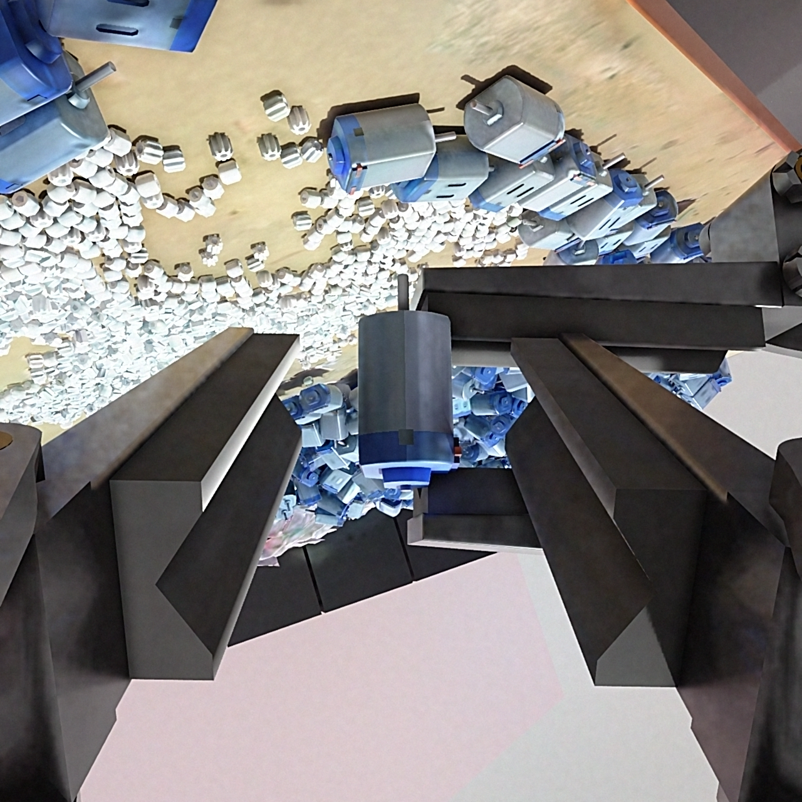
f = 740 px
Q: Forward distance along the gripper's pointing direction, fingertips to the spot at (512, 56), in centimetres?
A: Approximately 8.9 centimetres
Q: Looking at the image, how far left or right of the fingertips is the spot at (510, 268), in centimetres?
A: Right: 1.8 centimetres
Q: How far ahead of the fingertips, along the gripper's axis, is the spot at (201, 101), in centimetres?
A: Approximately 6.2 centimetres
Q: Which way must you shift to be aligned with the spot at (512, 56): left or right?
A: Right
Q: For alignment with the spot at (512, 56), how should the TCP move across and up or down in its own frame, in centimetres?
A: Right: 2.8 centimetres and up: 6.4 centimetres
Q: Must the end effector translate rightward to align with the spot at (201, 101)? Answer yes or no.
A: No
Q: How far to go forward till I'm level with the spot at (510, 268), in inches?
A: Approximately 0.5 inches
